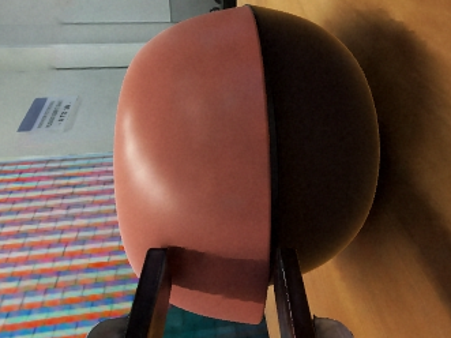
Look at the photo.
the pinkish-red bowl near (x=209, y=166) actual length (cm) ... 12.7
